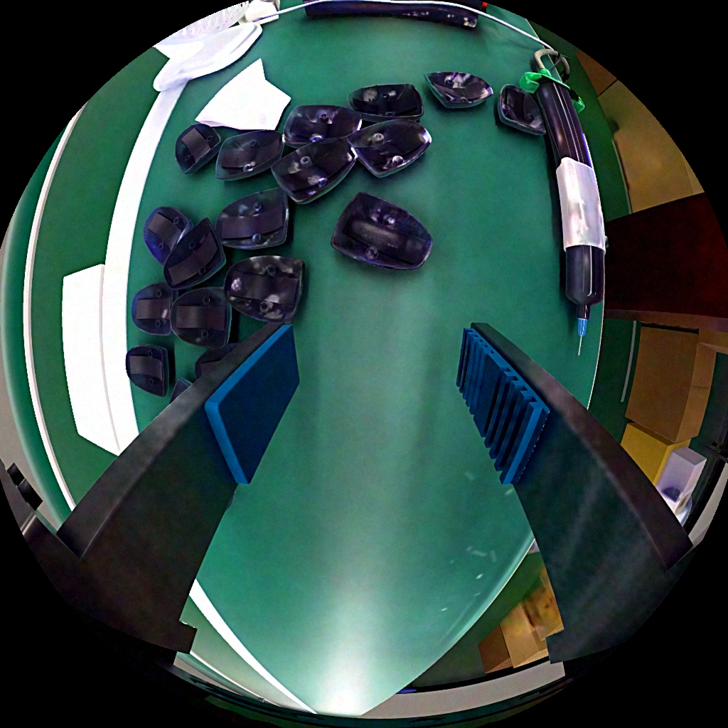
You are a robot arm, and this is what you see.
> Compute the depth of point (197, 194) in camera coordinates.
12.8 cm
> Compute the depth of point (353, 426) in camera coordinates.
15.1 cm
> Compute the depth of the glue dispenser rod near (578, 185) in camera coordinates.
9.2 cm
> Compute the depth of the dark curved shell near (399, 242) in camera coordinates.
12.4 cm
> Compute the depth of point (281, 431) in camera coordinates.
15.4 cm
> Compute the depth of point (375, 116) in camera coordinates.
10.2 cm
